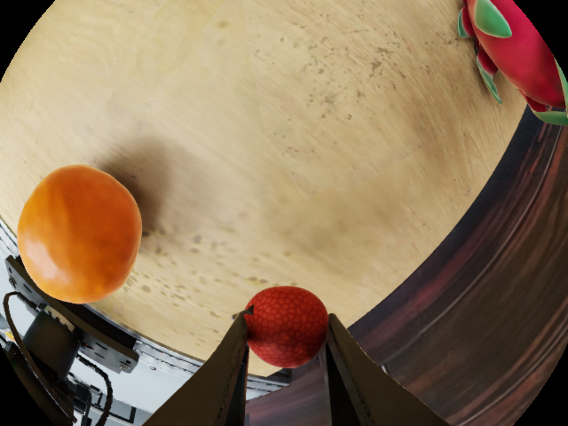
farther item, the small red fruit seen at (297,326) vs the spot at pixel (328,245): the spot at pixel (328,245)
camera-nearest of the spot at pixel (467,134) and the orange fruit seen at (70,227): the orange fruit seen at (70,227)
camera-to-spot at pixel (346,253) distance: 15 centimetres
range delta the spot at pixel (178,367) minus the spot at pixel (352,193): 8 centimetres
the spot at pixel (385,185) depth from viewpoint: 13 centimetres
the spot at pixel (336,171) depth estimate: 12 centimetres
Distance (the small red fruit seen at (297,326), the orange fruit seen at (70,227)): 10 centimetres
